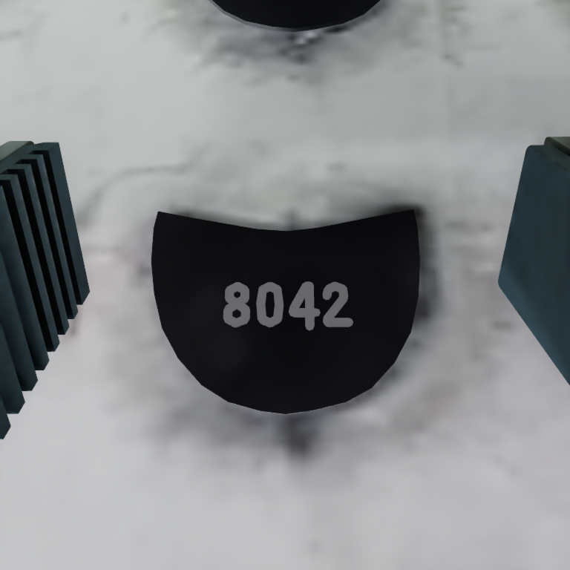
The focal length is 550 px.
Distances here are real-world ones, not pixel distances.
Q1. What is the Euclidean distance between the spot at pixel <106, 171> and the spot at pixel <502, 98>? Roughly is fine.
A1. They're about 0.09 meters apart.

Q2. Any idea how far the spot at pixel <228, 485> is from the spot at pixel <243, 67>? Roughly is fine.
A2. Roughly 0.09 meters.

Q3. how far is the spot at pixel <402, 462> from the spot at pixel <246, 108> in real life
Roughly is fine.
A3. ~0.08 meters

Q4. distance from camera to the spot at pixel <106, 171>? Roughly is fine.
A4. Estimated at 0.12 meters.

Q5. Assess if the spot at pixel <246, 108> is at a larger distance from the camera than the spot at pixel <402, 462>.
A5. yes

